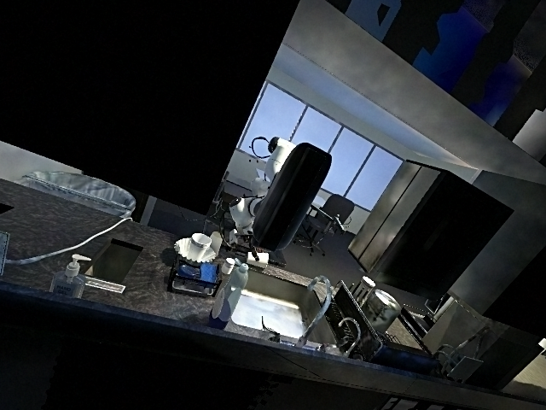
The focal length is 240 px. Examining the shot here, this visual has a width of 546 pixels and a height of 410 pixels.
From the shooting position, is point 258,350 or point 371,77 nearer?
point 371,77

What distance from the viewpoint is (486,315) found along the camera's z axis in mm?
834

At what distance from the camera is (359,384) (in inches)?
35.76

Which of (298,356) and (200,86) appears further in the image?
(298,356)

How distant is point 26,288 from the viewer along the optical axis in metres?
0.577

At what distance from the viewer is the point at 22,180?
4.176 feet

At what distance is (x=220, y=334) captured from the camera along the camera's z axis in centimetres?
71.4

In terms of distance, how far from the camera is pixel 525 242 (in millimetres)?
798

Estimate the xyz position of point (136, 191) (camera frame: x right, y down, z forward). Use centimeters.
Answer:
(-117.5, -11.2, 205.6)

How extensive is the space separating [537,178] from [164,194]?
3.756 feet

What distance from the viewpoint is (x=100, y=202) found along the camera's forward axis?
4.632 ft

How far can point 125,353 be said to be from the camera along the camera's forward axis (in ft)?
2.224

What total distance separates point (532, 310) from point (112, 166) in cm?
140.6

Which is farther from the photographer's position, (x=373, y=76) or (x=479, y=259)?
(x=479, y=259)

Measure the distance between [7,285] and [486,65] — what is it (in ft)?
3.993

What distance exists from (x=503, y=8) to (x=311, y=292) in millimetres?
1316

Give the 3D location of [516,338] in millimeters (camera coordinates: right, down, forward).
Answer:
(1149, 631, 1122)
